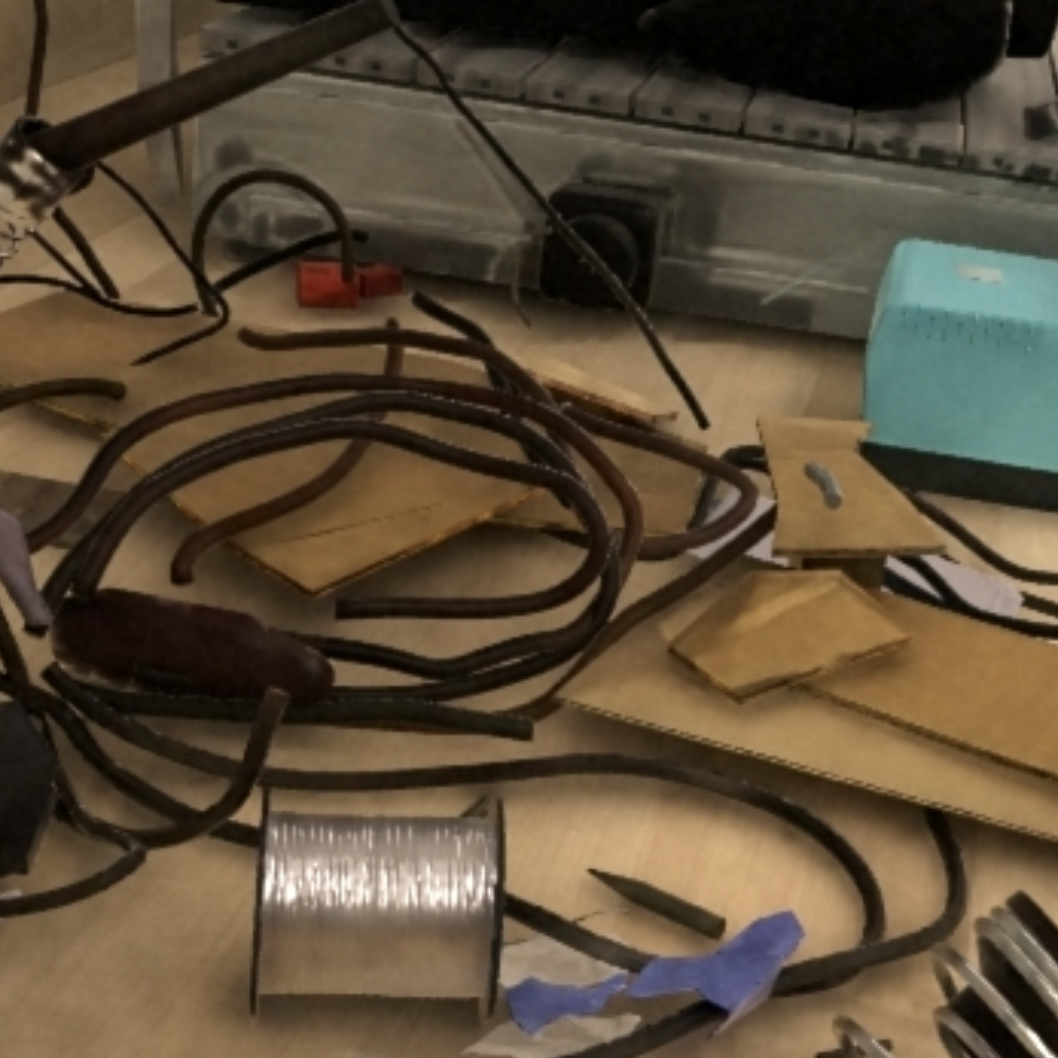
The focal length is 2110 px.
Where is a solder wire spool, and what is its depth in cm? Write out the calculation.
Location: (327, 931)
Edges: (256, 902), (502, 912)
Span in pixels = sqrt((502 - 256)**2 + (912 - 902)**2) = 246 px
Physical span ~ 5.4 cm
Distance = focal length * physical span / span in pixels = 2110 * 5.4 / 246 = 46.3 cm
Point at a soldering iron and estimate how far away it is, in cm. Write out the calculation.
Location: (147, 117)
Edges: (43, 157), (399, 12)
Span in pixels = sqrt((399 - 43)**2 + (157 - 12)**2) = 384 px
Physical span ~ 12.9 cm
Distance = focal length * physical span / span in pixels = 2110 * 12.9 / 384 = 70.9 cm
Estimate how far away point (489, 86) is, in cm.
99.2
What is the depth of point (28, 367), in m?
0.844
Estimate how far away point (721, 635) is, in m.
0.656
